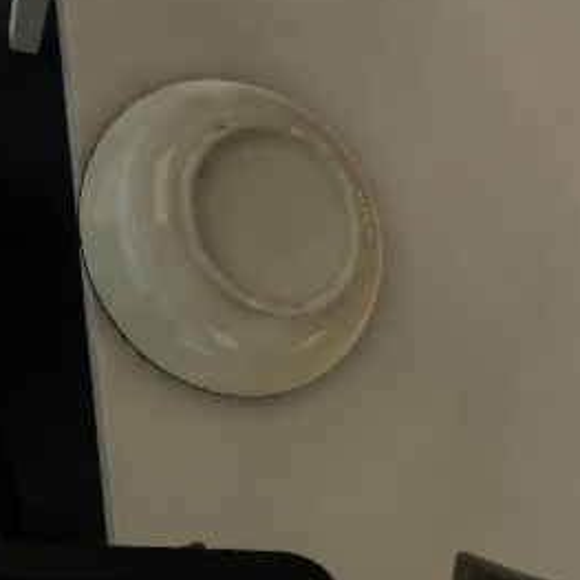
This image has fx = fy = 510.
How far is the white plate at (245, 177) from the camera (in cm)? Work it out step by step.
Physical size ≈ 16.5 cm
Opposite edges: (229, 81), (229, 396)
Size in pixels = 396 - 81 = 315 px
Distance = focal length * physical size / size in pixels = 510 * 16.5 / 315 = 26.7 cm
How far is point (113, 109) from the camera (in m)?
0.259
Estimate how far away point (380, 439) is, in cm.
31.1
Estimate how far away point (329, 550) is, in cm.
27.6
